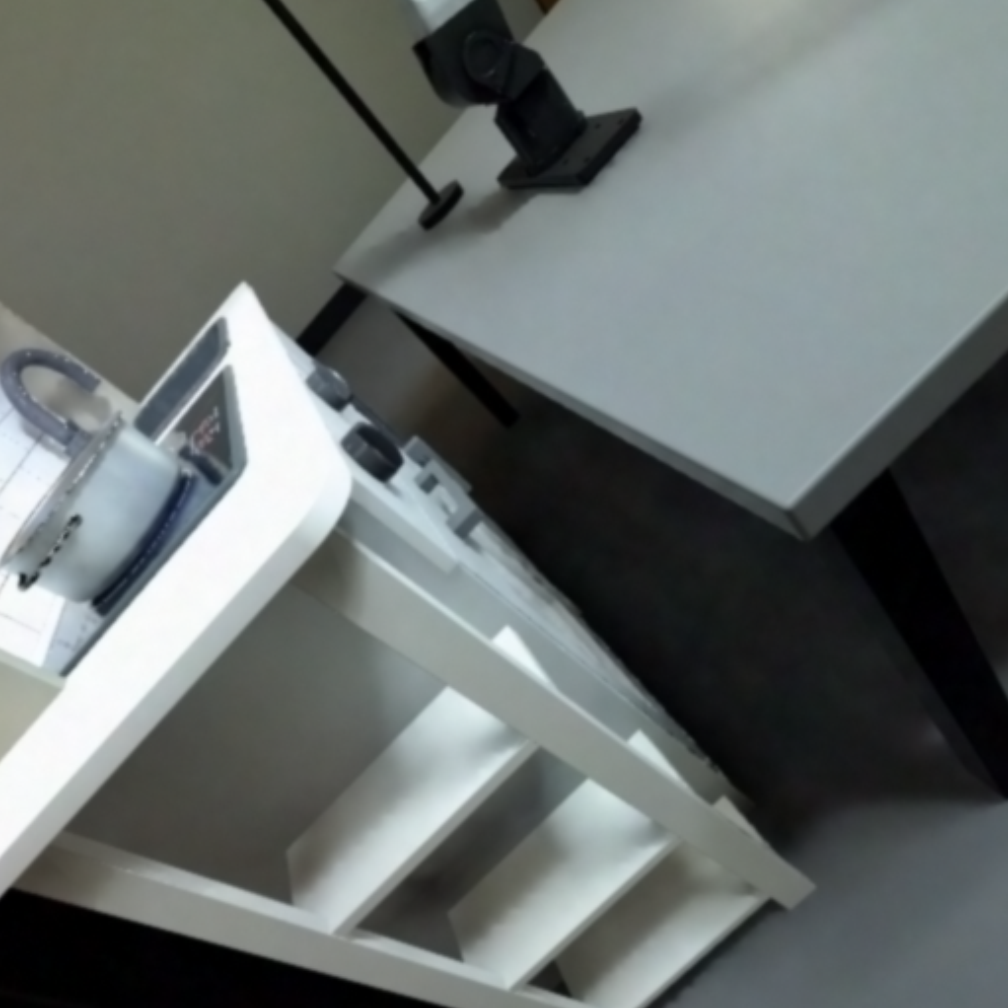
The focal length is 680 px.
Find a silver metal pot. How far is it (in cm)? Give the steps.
Location: (121, 509)
Endpoints: (40, 587), (155, 444)
Span in the image = √((155 − 40)² + (587 − 444)²) = 184 px
Real span ≈ 10.7 cm
Distance = focal length × real span / span in the image = 680 × 10.7 / 184 = 39.5 cm
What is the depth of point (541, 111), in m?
0.594
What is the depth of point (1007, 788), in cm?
50.2
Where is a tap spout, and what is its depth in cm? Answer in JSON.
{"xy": [34, 419], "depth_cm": 70.2}
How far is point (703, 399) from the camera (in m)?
0.323
